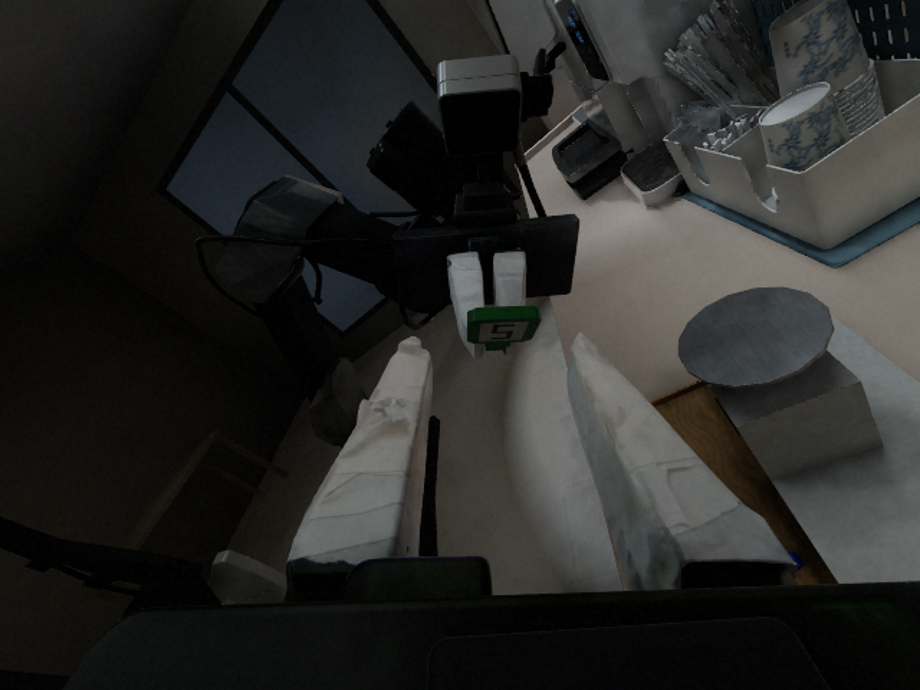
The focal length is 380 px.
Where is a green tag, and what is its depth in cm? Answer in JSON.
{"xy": [503, 319], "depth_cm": 13.2}
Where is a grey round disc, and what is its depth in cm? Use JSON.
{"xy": [795, 337], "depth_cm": 21.1}
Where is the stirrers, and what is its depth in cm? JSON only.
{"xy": [726, 84], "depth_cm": 49.0}
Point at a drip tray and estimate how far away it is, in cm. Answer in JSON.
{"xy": [641, 176], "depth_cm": 71.0}
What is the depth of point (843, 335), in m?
0.296
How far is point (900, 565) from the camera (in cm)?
20.6
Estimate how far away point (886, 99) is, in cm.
39.1
